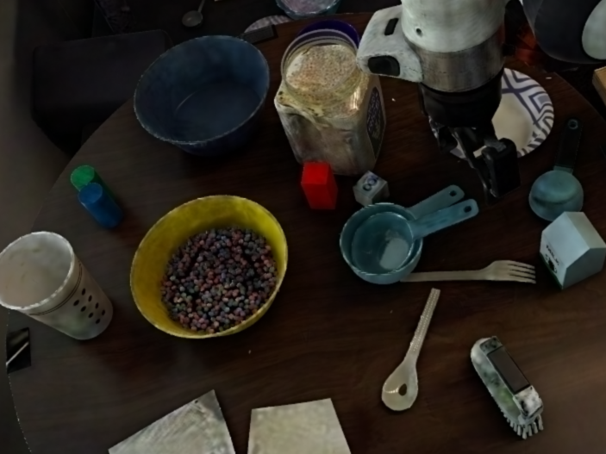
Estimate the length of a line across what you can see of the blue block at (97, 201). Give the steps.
Physical size ≈ 6.3 cm
Opposite edges: (83, 186), (118, 223)
Size in the image = sqrt((118 - 83)^2 + (223 - 186)^2) = 51 px
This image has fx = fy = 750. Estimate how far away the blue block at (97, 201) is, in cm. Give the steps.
Depth = focal length * physical size / size in the image = 750 * 6.3 / 51 = 92.6 cm
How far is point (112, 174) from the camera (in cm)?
97.1
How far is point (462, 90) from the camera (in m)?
0.650
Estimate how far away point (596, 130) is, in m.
0.922
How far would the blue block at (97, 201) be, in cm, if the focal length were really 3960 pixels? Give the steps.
Depth = focal length * physical size / size in the image = 3960 * 6.3 / 51 = 489.2 cm
